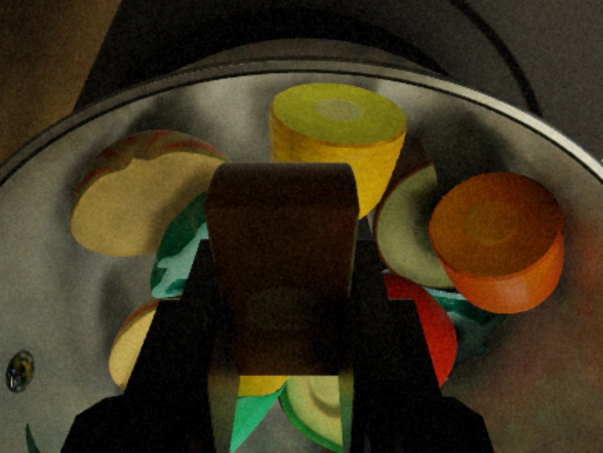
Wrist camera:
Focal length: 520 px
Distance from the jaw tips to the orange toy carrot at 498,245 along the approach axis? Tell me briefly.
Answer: 2.9 centimetres along the approach axis.
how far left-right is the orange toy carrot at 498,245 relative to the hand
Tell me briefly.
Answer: Roughly 5.6 centimetres right for the orange toy carrot at 498,245.
